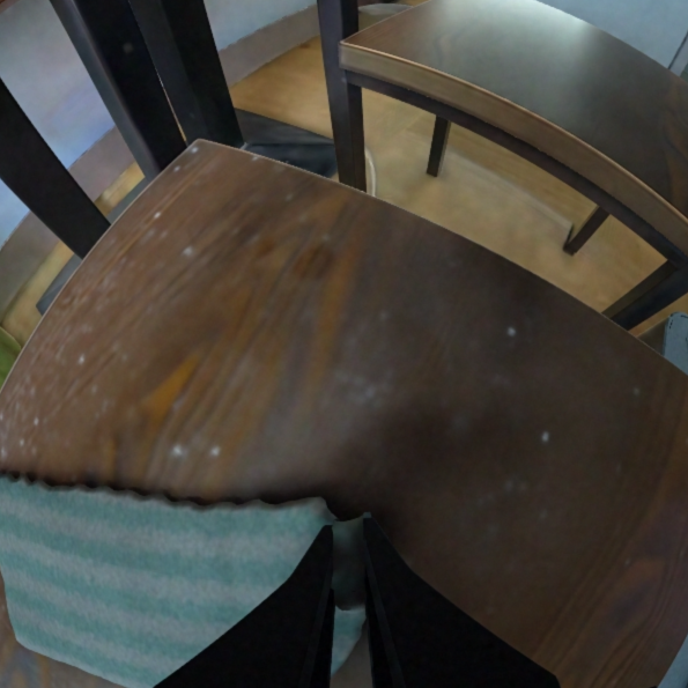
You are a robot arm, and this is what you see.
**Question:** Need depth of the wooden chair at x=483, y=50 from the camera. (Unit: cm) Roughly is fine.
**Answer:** 23 cm

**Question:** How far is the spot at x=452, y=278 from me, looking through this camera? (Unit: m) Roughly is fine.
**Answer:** 0.15 m

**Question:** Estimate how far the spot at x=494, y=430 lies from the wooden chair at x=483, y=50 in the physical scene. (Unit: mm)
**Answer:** 306 mm

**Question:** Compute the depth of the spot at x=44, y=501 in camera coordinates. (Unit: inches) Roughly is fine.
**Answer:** 4 in

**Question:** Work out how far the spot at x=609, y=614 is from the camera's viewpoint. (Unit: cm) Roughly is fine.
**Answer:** 9 cm

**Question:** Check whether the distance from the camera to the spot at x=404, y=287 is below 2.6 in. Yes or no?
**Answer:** no

